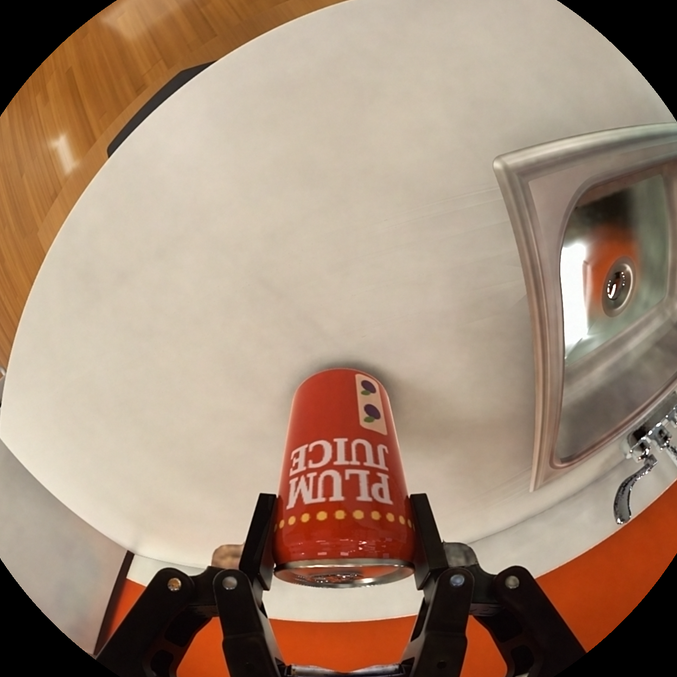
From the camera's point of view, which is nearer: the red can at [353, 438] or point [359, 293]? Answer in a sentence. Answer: That's the red can at [353, 438].
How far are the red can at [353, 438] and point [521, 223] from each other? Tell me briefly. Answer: Close to 13.5 cm.
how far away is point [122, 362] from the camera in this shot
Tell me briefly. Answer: About 16.3 cm.
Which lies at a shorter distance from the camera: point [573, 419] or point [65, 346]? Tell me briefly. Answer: Closer: point [65, 346]
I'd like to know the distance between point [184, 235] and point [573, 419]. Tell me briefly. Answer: Just about 45.7 cm.
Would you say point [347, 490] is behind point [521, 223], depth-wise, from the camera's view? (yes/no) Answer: No.
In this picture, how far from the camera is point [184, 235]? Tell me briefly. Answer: Approximately 12.3 cm.
